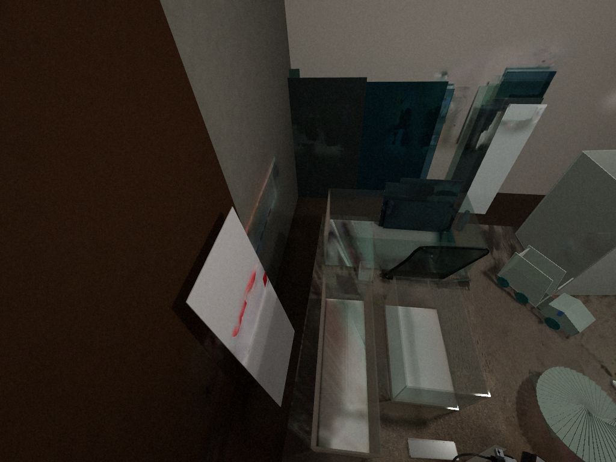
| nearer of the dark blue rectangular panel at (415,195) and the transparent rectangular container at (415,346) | transparent rectangular container |
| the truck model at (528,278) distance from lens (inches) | 43.2 |
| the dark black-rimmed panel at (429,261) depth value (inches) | 46.5 |
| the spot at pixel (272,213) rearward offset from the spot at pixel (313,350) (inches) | 34.4 |
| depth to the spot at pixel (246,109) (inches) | 53.1 |
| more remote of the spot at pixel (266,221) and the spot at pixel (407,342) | spot at pixel (266,221) |
